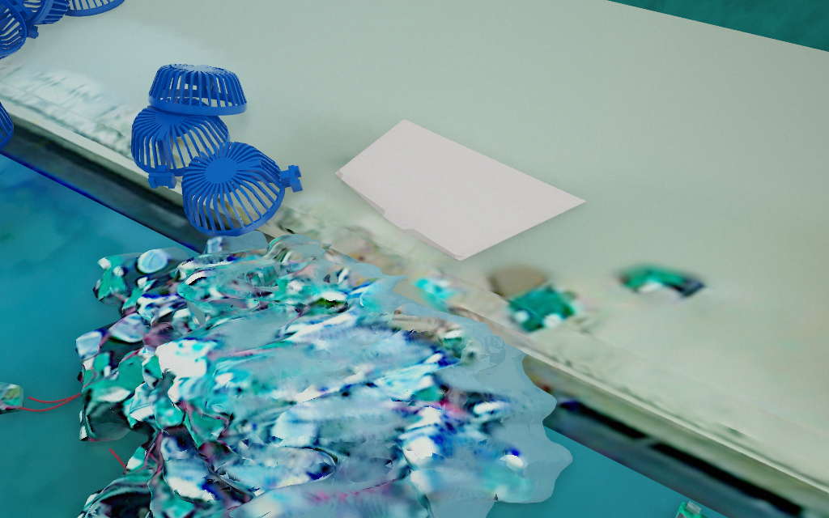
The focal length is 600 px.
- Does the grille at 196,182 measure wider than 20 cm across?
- nope
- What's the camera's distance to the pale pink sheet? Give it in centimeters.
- ~50.5 cm
